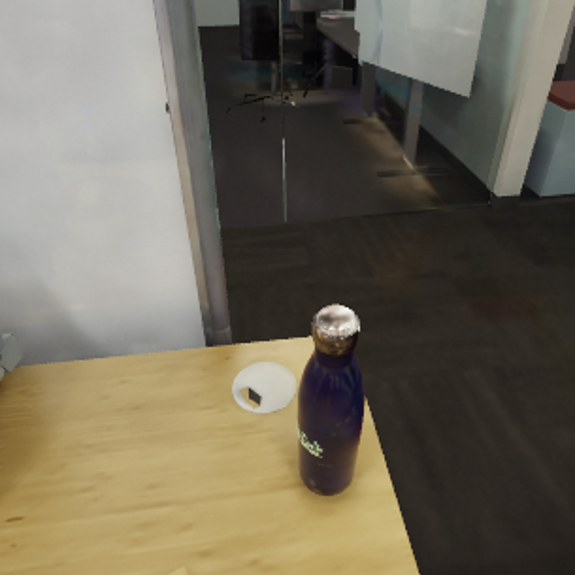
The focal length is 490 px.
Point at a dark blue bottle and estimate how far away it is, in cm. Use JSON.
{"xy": [332, 440], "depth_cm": 50.2}
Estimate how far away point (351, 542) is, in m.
0.536
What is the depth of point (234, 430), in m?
0.648
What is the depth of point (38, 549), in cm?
52.7
